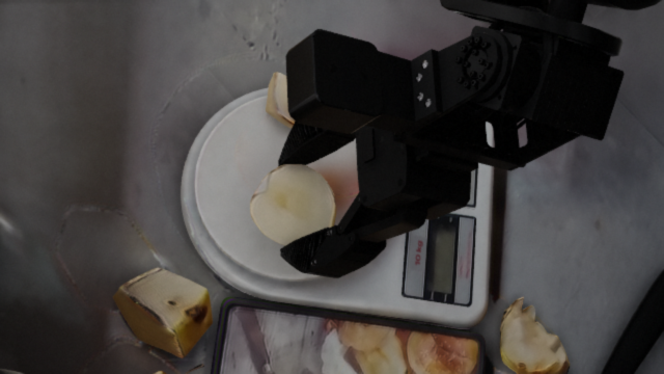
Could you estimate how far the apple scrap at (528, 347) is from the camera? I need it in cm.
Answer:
99.0
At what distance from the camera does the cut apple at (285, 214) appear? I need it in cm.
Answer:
91.2
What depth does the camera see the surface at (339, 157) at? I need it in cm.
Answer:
98.6
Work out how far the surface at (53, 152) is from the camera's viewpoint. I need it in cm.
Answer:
100.2
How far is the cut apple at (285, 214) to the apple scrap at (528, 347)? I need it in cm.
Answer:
22.7
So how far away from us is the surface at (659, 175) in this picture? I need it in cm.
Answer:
105.8
